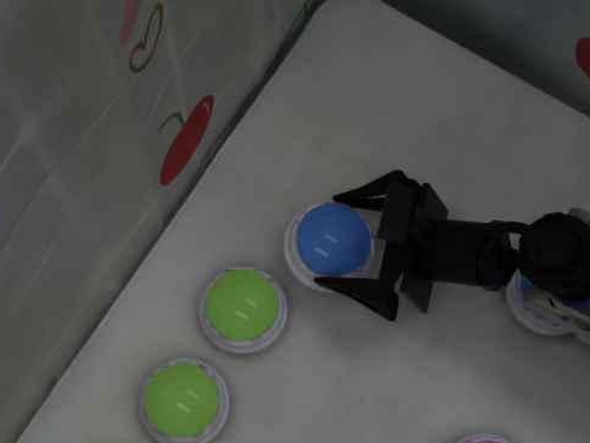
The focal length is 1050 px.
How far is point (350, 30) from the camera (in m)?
1.129
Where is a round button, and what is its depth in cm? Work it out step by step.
Location: (314, 234)
Endpoints: (287, 263), (368, 226)
Size in the image = √((368 - 287)² + (263 - 226)²) = 89 px
Actual size ≈ 8.4 cm
Distance = focal length × actual size / size in the image = 1050 × 8.4 / 89 = 99.1 cm
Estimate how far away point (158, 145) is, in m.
0.919
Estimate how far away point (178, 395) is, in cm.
99.1
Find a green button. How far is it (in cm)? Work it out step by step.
Location: (167, 400)
Endpoints: (139, 403), (229, 403)
Size in the image = 229 - 139 = 90 px
Actual size ≈ 8.6 cm
Distance = focal length × actual size / size in the image = 1050 × 8.6 / 90 = 100.3 cm
